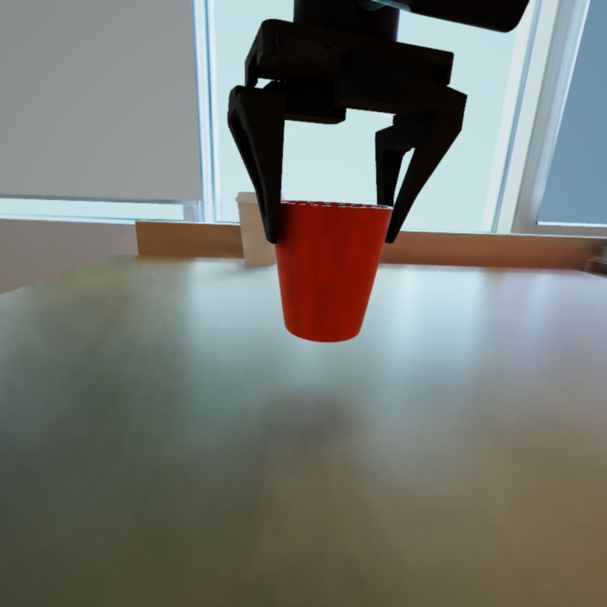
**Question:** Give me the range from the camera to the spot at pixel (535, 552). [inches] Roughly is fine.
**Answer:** 5 in

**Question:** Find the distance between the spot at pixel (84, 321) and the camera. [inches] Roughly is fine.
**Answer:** 14 in

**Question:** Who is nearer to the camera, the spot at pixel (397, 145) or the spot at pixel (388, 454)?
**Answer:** The spot at pixel (388, 454)

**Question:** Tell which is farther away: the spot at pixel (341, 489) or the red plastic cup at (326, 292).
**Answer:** The red plastic cup at (326, 292)

